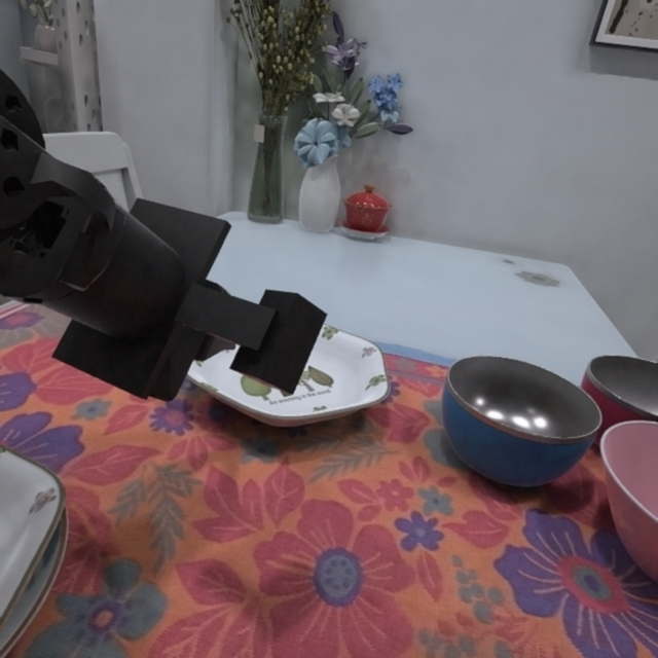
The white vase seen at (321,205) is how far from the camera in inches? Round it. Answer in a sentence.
Judging by eye, the white vase seen at (321,205) is 41 in from the camera.
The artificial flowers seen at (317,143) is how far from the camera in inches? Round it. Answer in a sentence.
Judging by eye, the artificial flowers seen at (317,143) are 39 in from the camera.
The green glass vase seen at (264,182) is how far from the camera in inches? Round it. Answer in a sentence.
Judging by eye, the green glass vase seen at (264,182) is 41 in from the camera.
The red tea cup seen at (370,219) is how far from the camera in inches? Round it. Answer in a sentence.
Judging by eye, the red tea cup seen at (370,219) is 41 in from the camera.
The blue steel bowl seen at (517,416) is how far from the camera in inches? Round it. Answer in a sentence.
Judging by eye, the blue steel bowl seen at (517,416) is 18 in from the camera.
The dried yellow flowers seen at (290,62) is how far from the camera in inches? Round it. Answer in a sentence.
Judging by eye, the dried yellow flowers seen at (290,62) are 38 in from the camera.
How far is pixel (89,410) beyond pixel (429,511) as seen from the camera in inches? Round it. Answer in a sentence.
The distance from the camera to pixel (89,410) exceeds that to pixel (429,511) by 2 in.
